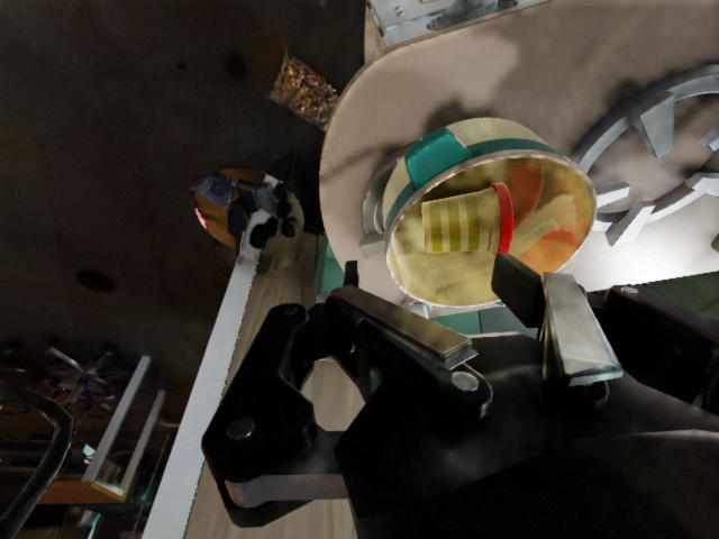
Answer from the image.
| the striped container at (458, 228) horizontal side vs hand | right |
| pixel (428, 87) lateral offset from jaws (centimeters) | right: 1.2 |
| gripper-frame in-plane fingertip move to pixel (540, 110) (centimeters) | right: 9.4 and up: 8.3 |
